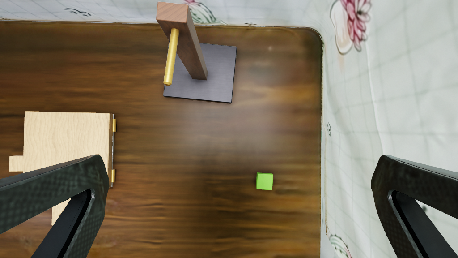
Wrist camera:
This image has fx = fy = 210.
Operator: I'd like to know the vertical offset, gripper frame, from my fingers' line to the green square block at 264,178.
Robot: down: 20 cm
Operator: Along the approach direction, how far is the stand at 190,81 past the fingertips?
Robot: 31 cm
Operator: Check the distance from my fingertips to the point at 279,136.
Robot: 32 cm
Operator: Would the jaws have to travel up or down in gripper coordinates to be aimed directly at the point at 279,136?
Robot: down
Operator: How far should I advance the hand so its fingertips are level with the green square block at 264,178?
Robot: 23 cm
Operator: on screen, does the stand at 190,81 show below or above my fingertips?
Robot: above
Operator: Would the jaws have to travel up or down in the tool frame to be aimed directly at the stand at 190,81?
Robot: down
